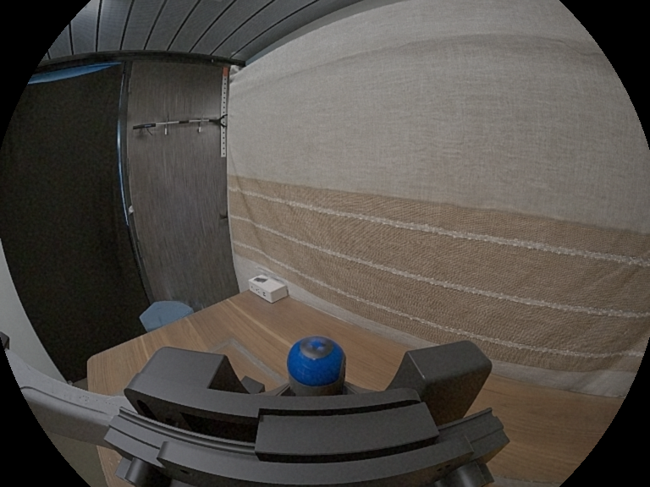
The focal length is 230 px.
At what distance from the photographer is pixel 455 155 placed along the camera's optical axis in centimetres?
35.3

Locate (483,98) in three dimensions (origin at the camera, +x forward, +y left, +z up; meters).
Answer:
(0.283, -0.276, 0.253)

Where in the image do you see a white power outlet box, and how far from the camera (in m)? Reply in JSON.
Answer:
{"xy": [274, 288], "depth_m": 0.761}

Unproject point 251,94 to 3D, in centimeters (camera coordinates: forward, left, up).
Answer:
(64.6, 24.6, 50.3)

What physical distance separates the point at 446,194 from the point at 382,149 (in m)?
0.159

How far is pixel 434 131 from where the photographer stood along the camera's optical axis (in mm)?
364

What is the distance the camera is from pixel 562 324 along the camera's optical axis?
0.875 ft

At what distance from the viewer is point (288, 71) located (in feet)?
1.728

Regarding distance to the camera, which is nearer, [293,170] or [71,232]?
[293,170]

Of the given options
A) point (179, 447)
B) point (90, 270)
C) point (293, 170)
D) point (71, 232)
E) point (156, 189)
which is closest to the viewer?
point (179, 447)

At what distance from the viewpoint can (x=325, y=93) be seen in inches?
19.01

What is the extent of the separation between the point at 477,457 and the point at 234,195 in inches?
37.42

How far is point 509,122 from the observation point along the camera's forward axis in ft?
0.880

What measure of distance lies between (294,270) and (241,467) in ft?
2.370

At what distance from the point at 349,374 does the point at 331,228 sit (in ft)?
1.164

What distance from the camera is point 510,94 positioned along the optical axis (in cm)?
24.8

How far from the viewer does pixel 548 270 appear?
0.281m

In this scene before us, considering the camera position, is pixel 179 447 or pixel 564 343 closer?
pixel 179 447
